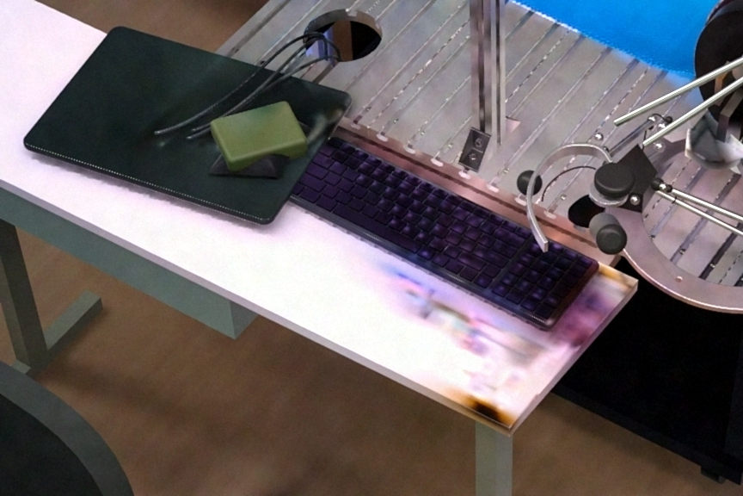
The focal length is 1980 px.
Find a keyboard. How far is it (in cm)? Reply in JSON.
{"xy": [362, 209], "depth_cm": 232.9}
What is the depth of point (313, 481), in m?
2.968
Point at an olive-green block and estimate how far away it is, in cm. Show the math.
Location: (259, 154)
Edge pixels: (213, 137), (306, 140)
Size in the image = √((306 - 213)² + (140 - 137)²) = 93 px
True size ≈ 11.2 cm
Distance = focal length · true size / size in the image = 1980 · 11.2 / 93 = 238.5 cm
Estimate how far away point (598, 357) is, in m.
2.952
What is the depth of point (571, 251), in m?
2.281
